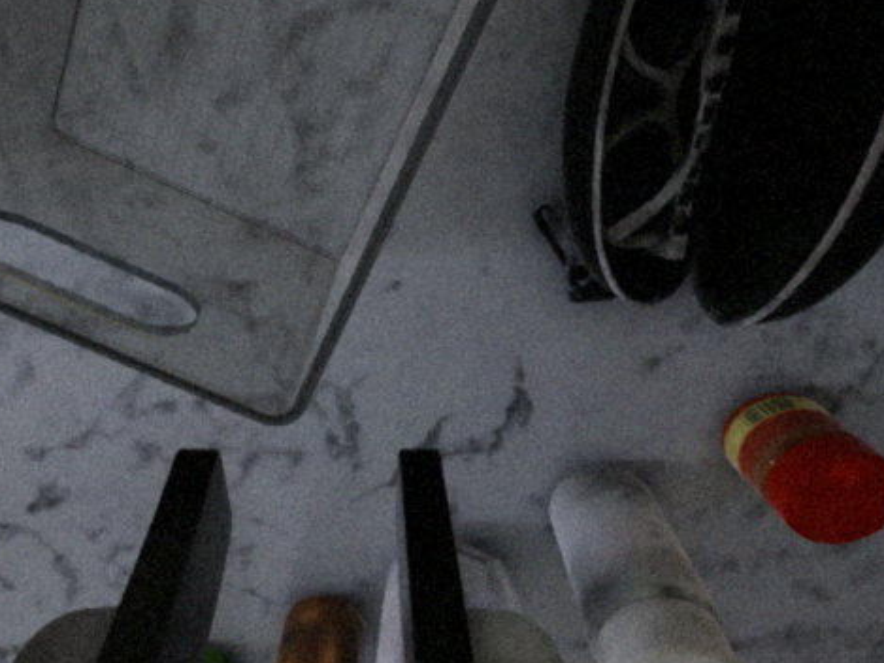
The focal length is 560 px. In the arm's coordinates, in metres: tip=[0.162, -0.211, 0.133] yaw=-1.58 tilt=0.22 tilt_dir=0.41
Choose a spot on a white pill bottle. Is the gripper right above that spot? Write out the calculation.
White pill bottle: pixel (613, 569)
Where the gripper would land: (373, 241)
Offset right in the image ≈ 0.104 m
Offset up in the image ≈ -0.118 m
Image right, in the arm's axes = (cos(yaw), sin(yaw)) = (cos(-1.58), sin(-1.58)) = (-0.009, -1.000)
Image up, in the arm's axes = (-sin(yaw), cos(yaw)) = (1.000, -0.009)
Move = offset right × image right + offset up × image up = 0.104 × (-0.009, -1.000) + (-0.118) × (1.000, -0.009) = (-0.119, -0.103) m
New position = tip + move = (0.162, -0.211) + (-0.119, -0.103) = (0.043, -0.314) m
Distance to move = √((-0.119)² + (-0.103)²) = 0.157 m
Lined up (within 0.02 m)? 0.157 ≥ 0.02, so no
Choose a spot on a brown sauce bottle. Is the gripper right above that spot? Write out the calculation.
Brown sauce bottle: pixel (334, 630)
Where the gripper would land: (373, 241)
Offset right in the image ≈ -0.017 m
Offset up in the image ≈ -0.217 m
Image right, in the arm's axes = (cos(yaw), sin(yaw)) = (cos(-1.58), sin(-1.58)) = (-0.009, -1.000)
Image up, in the arm's axes = (-sin(yaw), cos(yaw)) = (1.000, -0.009)
Move = offset right × image right + offset up × image up = -0.017 × (-0.009, -1.000) + (-0.217) × (1.000, -0.009) = (-0.217, 0.019) m
New position = tip + move = (0.162, -0.211) + (-0.217, 0.019) = (-0.055, -0.192) m
Distance to move = √((-0.217)² + 0.019²) = 0.218 m
Lined up (within 0.02 m)? 0.218 ≥ 0.02, so no
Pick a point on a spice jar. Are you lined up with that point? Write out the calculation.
Spice jar: pixel (777, 413)
Where the gripper would land: (373, 241)
Offset right in the image ≈ 0.182 m
Offset up in the image ≈ -0.068 m
Image right, in the arm's axes = (cos(yaw), sin(yaw)) = (cos(-1.58), sin(-1.58)) = (-0.009, -1.000)
Image up, in the arm's axes = (-sin(yaw), cos(yaw)) = (1.000, -0.009)
Move = offset right × image right + offset up × image up = 0.182 × (-0.009, -1.000) + (-0.068) × (1.000, -0.009) = (-0.070, -0.181) m
New position = tip + move = (0.162, -0.211) + (-0.070, -0.181) = (0.092, -0.392) m
Distance to move = √((-0.070)² + (-0.181)²) = 0.194 m
Lined up (within 0.02 m)? 0.194 ≥ 0.02, so no
